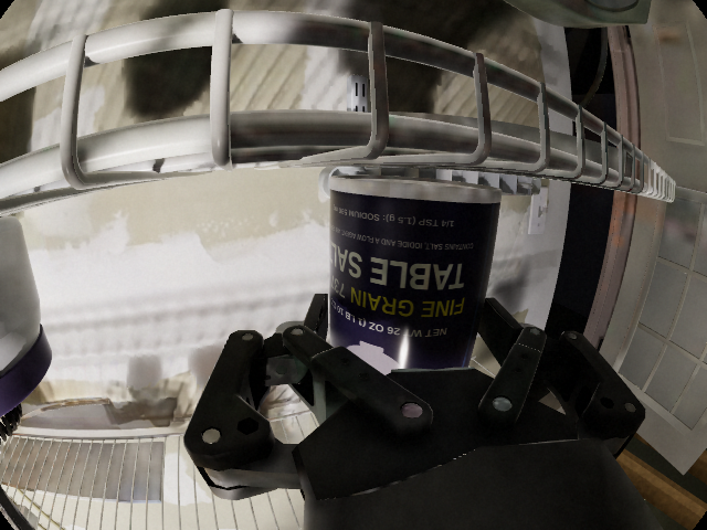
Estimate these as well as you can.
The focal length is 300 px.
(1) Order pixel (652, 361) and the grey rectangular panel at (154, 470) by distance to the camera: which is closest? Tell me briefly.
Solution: The grey rectangular panel at (154, 470), by the look of it.
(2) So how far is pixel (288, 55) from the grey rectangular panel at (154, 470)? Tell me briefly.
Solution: Approximately 23.8 inches.
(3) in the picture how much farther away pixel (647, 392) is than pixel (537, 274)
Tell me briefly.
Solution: Looks like 5.5 inches.
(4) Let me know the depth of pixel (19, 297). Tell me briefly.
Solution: Looks like 2.9 inches.
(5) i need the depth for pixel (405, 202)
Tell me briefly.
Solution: 4.1 inches from the camera.
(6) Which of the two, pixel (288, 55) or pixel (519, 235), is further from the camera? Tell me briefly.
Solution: Looks like pixel (519, 235).
